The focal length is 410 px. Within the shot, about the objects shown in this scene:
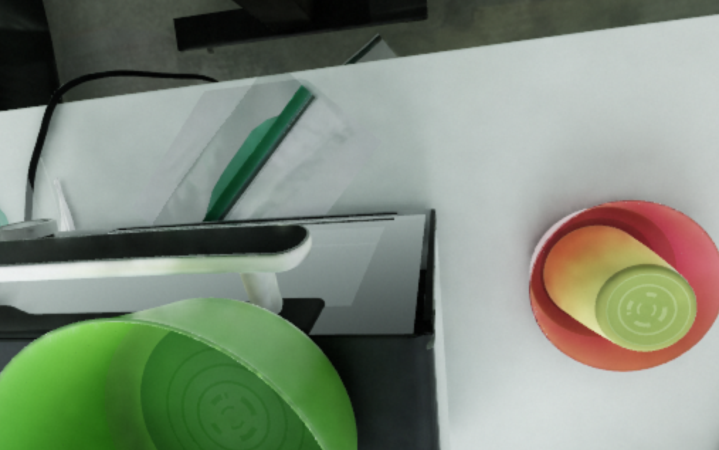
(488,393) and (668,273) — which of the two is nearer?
(668,273)

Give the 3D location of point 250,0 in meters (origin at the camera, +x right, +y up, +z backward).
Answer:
(-0.210, 0.432, -0.806)

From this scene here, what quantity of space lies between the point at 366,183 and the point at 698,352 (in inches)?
11.55

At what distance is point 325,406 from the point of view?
4.57 inches

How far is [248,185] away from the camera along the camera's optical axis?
1.191 feet

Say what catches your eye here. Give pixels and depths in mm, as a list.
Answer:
- black power cord [81, 78]: 399 mm
- yellow cup [634, 301]: 236 mm

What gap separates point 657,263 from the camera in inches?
9.28

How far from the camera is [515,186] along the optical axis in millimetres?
322

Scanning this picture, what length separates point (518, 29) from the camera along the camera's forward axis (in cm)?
97.6

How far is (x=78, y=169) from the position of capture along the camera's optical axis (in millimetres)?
398

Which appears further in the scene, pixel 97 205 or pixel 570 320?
pixel 97 205

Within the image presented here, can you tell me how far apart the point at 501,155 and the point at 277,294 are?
229 millimetres

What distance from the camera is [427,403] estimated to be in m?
0.147

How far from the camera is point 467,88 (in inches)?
12.56

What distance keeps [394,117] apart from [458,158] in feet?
0.201

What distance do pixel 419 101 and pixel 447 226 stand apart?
103 millimetres

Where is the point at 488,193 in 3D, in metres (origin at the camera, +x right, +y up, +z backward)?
(0.104, 0.025, -0.327)
